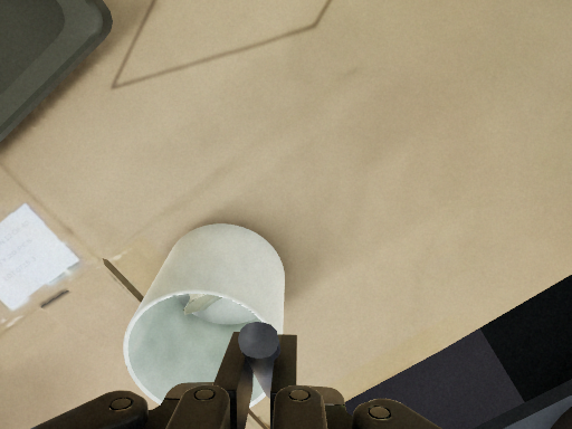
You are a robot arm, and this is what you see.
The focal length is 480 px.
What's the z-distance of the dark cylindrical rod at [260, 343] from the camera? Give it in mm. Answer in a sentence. The distance between the camera and the dark cylindrical rod at [260, 343] comes out to 131 millimetres.
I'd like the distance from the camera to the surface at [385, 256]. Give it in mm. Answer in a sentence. From where the picture was taken, the surface at [385, 256] is about 323 millimetres away.
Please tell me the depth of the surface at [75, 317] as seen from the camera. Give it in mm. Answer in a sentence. The image puts the surface at [75, 317] at a depth of 346 millimetres.
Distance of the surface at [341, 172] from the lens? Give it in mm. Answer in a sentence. The depth of the surface at [341, 172] is 302 millimetres.
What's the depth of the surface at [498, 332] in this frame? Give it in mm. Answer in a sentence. The surface at [498, 332] lies at roughly 500 millimetres from the camera.
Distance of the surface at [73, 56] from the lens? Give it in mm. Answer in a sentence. The surface at [73, 56] has a depth from the camera of 207 millimetres.
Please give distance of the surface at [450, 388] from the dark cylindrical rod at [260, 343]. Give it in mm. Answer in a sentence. Measured point to point, the surface at [450, 388] and the dark cylindrical rod at [260, 343] are 1327 millimetres apart.
